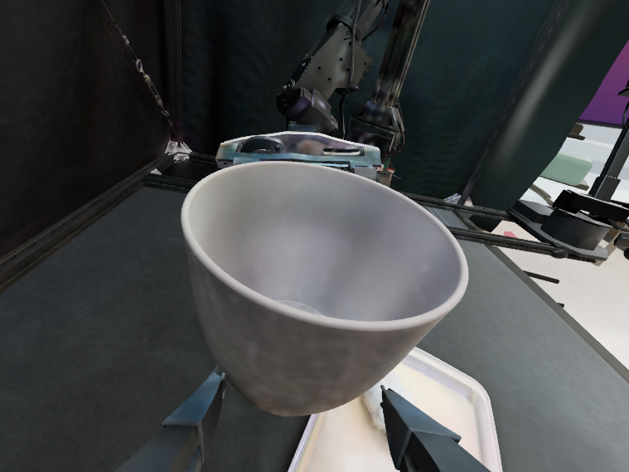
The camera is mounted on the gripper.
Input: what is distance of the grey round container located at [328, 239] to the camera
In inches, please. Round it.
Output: 8 inches
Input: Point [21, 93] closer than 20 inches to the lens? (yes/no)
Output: Yes
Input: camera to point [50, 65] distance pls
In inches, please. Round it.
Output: 12 inches
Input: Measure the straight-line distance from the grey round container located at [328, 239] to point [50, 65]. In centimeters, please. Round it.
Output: 40 centimeters
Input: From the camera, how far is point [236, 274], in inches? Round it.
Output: 7 inches
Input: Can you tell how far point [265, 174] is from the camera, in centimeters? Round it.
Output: 17 centimeters
